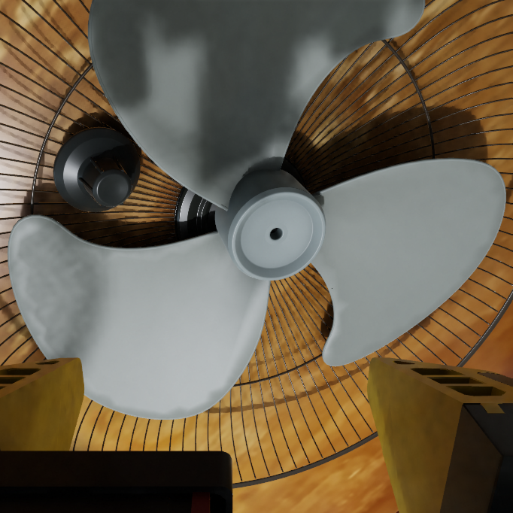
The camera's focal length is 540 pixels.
**Question:** To get the tool pointing straight at the black fan hub cap, which way do I go and by how much (m)? Just the number. Positive means right and up.
**Answer:** (-0.083, +0.033)

**Question:** The gripper must shift which way to line up with the spot at <122, 265>, left or right?
**Answer:** left

**Question:** What's the left-right separation from the fingertips to the spot at <214, 198> (m)? Just the number. Count right as positive.
**Answer:** -0.007

**Question:** Please report the distance between the fingertips and the spot at <398, 282>. Use m. Just the number.
**Answer:** 0.302

